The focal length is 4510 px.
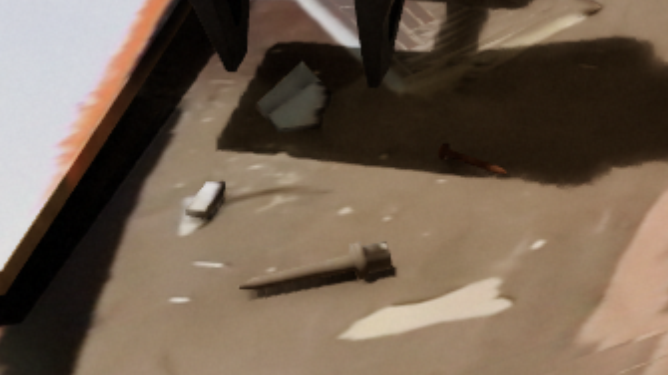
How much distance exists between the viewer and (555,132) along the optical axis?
1.472 m

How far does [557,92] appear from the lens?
1.493 metres

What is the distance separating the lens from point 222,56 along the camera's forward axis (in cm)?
147.7

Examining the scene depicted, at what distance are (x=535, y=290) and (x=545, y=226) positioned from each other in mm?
36

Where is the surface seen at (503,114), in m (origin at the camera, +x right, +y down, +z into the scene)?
(0.056, -0.024, 1.484)

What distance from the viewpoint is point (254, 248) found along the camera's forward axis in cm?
142.5

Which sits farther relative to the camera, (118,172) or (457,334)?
(118,172)

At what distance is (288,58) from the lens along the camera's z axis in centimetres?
152.2

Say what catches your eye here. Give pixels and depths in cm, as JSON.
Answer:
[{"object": "screw", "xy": [371, 258], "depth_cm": 140.3}, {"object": "chip", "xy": [302, 96], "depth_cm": 149.6}]

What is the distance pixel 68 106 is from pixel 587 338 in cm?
19.9

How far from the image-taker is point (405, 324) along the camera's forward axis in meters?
1.384

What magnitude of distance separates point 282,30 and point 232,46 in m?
0.063

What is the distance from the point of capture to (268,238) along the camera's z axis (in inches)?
56.27

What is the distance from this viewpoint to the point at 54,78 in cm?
147.7

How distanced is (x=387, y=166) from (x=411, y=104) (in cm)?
3.8

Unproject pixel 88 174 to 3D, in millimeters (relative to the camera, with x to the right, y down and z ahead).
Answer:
(-80, -4, 1467)
